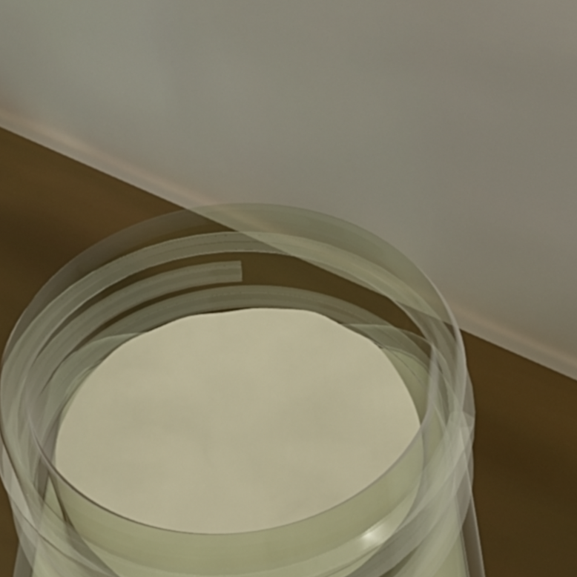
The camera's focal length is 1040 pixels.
(1) What depth does the camera see pixel 0,563 at (centimeters)? Answer in JSON.
Solution: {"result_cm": 18.0}
(2) Which of the two, pixel 12,242 or pixel 400,394, is further from the camera? Answer in JSON.
Solution: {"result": "pixel 12,242"}
(3) Pixel 297,331 and pixel 99,230: how much farther off is the second one (centimeters)? Answer in JSON.
Solution: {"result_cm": 14.7}
(4) Depth estimate for pixel 99,440, please. (in centimeters) Answer in JSON.
Solution: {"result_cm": 8.6}
(5) How far off is pixel 303,370 from whoever took this picture (centimeters)? Answer in JSON.
Solution: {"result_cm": 9.2}
(6) Using depth, how far is pixel 99,230 from pixel 303,370 (centimeters)? Answer in JSON.
Solution: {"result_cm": 15.8}
